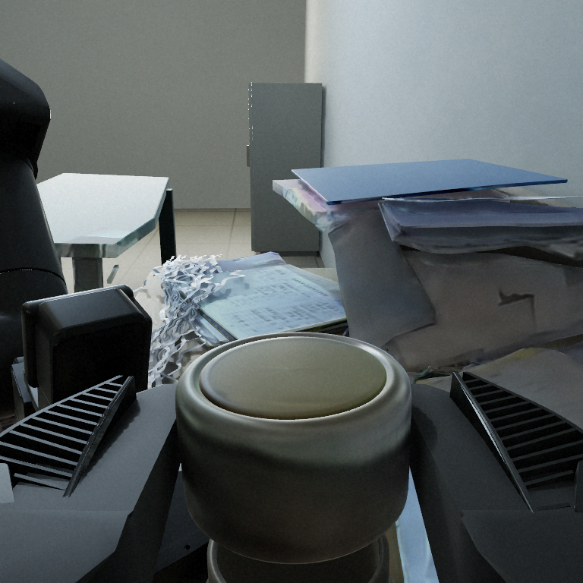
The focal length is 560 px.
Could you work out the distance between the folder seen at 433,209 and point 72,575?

About 57 cm apart.

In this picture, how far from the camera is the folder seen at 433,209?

About 61 cm from the camera.

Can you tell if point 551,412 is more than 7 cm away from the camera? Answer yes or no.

yes

